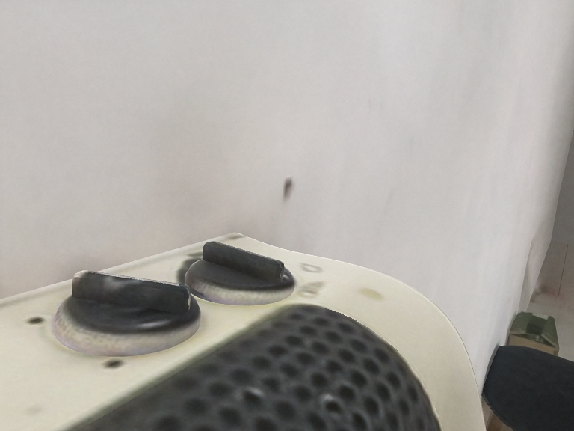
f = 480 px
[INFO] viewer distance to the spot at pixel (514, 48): 0.71 m
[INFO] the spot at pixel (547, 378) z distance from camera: 1.36 m
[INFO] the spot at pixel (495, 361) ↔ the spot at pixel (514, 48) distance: 1.05 m
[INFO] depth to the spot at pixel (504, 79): 0.69 m
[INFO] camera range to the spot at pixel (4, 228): 0.12 m
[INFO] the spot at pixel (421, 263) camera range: 0.49 m
